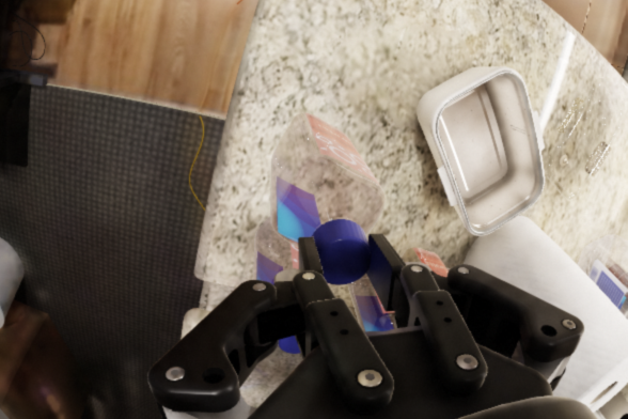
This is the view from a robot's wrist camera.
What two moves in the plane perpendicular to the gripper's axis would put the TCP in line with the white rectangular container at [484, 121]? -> 21.7 cm to the right; 6.3 cm up.
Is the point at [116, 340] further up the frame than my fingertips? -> No.
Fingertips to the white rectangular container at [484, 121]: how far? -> 30.7 cm.
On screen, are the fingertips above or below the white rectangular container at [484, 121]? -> Below.
